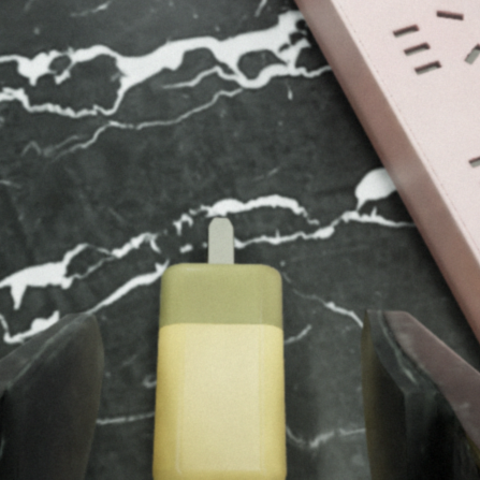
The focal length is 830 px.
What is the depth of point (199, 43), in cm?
25.2
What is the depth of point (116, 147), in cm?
23.4
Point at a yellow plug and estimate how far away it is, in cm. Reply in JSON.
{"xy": [217, 440], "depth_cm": 16.1}
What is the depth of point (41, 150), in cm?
23.2
